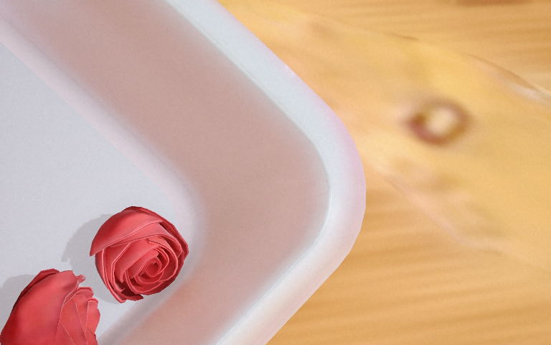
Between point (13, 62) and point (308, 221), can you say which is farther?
point (13, 62)

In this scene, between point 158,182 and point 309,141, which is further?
point 158,182

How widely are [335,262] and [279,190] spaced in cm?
4.2

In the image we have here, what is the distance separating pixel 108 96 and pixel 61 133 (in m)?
0.022

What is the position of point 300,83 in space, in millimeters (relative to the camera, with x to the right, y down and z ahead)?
(8, -27, 335)

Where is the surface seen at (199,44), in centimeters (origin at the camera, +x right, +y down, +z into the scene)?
(-2.4, -4.0, 34.1)

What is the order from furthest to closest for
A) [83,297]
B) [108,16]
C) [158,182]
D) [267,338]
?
[158,182], [108,16], [83,297], [267,338]

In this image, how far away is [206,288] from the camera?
0.341 metres

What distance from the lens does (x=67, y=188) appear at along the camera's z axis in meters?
0.379

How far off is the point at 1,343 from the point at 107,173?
3.01 inches

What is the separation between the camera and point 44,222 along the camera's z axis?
14.64 inches

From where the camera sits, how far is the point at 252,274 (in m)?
0.323

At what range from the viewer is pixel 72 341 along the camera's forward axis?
12.87 inches

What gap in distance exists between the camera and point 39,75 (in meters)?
0.397

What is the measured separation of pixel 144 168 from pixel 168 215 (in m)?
0.020

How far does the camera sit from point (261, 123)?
0.340 metres

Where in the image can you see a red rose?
(152, 261)

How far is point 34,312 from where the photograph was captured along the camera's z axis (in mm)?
327
